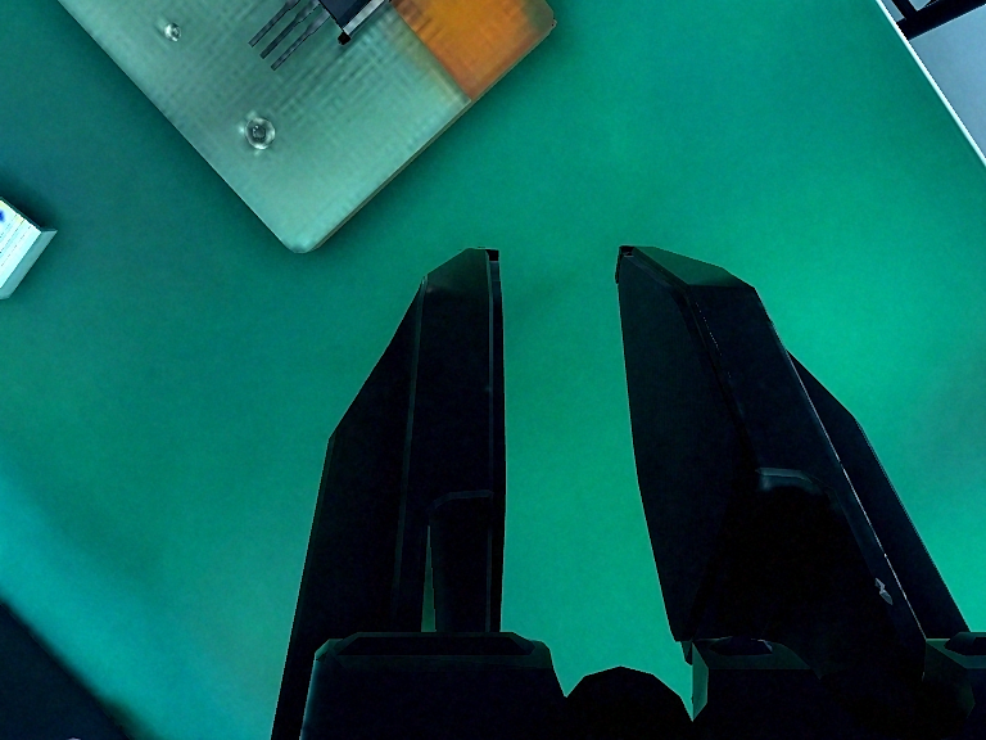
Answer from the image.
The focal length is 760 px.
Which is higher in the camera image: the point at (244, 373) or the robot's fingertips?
The robot's fingertips.
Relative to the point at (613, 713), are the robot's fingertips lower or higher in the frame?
Higher.
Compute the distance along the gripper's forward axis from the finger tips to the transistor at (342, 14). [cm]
4.1cm.
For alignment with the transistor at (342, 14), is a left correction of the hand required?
Yes.
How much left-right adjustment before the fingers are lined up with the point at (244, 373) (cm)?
Left: 5.9cm.
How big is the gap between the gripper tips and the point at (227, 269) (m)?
0.071m.
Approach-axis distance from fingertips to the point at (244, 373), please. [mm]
21mm.
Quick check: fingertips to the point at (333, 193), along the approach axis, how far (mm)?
30mm.
